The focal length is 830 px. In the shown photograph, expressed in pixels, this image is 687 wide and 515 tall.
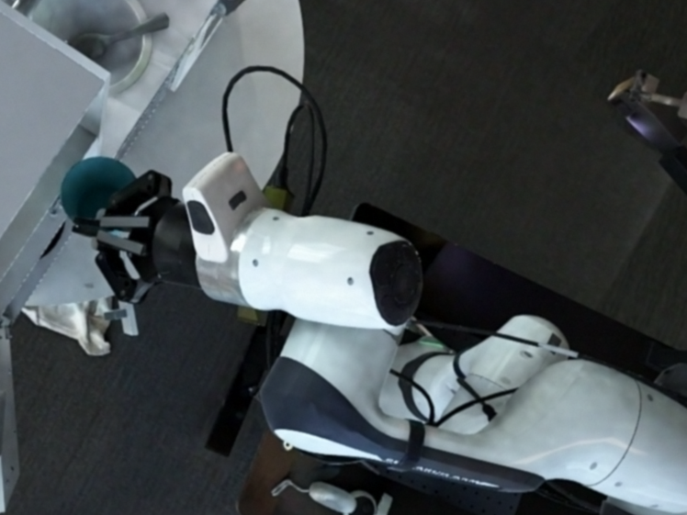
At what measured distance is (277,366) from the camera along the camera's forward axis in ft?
2.340

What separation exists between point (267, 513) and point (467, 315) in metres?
0.517

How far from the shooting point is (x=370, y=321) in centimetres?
64.9

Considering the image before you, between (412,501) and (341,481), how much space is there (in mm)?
143

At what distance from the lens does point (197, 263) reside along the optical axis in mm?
701

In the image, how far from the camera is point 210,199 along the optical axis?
670 millimetres

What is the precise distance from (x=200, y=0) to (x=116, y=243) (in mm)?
491

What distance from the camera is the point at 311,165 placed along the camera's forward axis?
0.743m

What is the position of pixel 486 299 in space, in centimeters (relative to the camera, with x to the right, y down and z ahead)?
(27.1, 8.1, 159.4)

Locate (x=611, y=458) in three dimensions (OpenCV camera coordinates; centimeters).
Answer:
(23.3, 17.6, 73.1)

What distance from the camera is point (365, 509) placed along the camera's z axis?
1.445m

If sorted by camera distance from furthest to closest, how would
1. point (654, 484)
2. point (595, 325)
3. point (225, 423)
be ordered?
point (225, 423)
point (595, 325)
point (654, 484)

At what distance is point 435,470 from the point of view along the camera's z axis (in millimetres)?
715

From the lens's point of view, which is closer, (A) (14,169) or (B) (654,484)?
(A) (14,169)

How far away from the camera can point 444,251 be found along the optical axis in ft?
5.177

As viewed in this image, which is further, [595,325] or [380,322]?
[595,325]

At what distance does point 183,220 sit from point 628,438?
0.432 m
